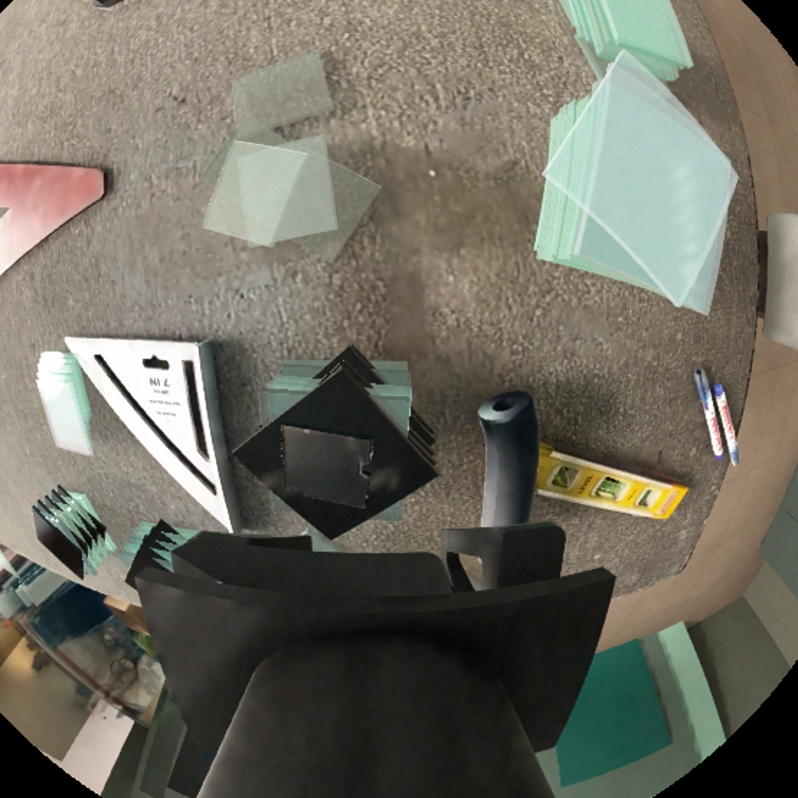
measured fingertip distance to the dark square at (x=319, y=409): 3 inches
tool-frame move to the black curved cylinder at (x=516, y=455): 4 inches right, 1 inch up, 2 inches forward
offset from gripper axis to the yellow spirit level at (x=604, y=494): 8 inches right / 1 inch down
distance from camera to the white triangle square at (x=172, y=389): 10 inches
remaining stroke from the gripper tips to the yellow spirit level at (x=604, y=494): 5 inches
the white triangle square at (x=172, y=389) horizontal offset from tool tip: 7 inches left
